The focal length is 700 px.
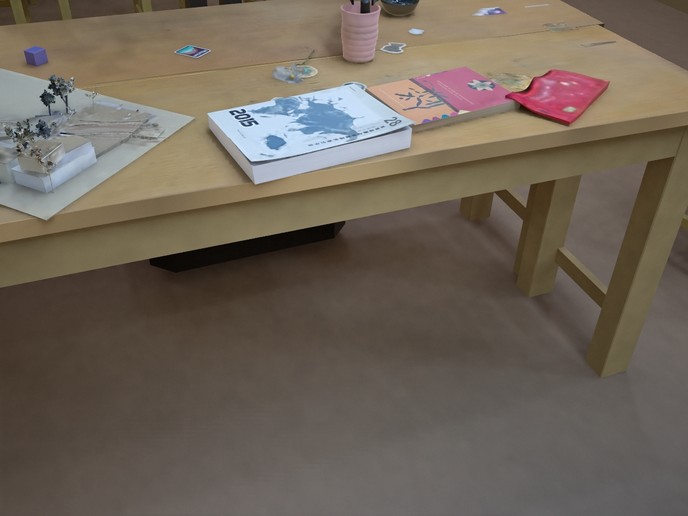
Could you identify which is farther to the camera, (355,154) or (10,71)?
(10,71)

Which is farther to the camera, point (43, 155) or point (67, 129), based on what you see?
point (67, 129)

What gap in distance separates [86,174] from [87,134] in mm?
114

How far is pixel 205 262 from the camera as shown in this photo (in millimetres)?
2008

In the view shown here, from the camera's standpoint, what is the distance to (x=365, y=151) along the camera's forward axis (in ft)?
3.624

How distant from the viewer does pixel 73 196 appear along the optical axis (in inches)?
39.45

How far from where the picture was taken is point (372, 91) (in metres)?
1.278

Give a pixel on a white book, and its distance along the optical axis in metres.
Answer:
(322, 120), 1.145 metres

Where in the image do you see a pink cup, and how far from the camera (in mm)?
(366, 34), 1386 mm

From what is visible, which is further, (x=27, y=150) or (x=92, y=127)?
(x=92, y=127)

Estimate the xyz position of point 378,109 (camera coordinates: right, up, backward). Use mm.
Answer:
(58, 249, -1174)

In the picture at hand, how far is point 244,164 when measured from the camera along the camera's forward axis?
1.057 meters

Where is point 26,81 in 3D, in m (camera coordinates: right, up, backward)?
(-0.594, 0.329, -1.313)

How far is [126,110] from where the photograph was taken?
1210 millimetres

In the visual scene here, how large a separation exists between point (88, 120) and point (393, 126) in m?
0.512

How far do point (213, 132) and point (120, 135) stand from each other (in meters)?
0.149

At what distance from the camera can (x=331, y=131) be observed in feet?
3.642

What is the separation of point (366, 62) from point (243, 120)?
0.399m

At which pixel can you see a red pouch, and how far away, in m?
[582,90], 1.313 m

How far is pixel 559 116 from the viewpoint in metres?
1.225

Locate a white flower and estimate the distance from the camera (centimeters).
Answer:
(289, 72), 134.0 centimeters
